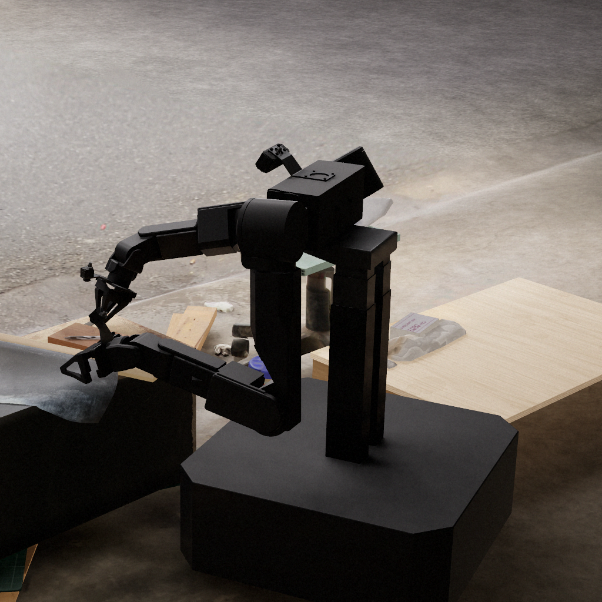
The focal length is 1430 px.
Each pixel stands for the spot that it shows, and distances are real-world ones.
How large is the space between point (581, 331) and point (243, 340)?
970 millimetres

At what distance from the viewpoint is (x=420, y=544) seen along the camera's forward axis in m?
2.789

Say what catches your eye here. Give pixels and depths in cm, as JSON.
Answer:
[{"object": "crumpled grey bag", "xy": [425, 343], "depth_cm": 377.0}]

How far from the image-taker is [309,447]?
122.55 inches

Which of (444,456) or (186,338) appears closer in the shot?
(444,456)

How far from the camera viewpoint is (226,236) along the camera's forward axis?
338.8 cm

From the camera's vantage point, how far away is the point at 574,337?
3913mm

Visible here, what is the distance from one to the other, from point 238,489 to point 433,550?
419 millimetres

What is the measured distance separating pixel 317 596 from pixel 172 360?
1.857ft

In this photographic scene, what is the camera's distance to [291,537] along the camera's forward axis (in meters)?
2.892

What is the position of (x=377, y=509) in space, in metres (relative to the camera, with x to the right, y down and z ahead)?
(0.154, 0.418, 2.863)

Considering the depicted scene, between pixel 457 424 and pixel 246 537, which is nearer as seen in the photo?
pixel 246 537

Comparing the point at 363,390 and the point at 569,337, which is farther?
the point at 569,337

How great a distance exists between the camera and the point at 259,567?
294.9cm

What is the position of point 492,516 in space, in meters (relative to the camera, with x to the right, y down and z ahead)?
(0.417, 0.469, 3.112)

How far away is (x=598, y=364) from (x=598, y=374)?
0.071 meters

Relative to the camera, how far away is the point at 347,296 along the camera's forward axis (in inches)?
115.51

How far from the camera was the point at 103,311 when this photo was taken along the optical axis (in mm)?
2998
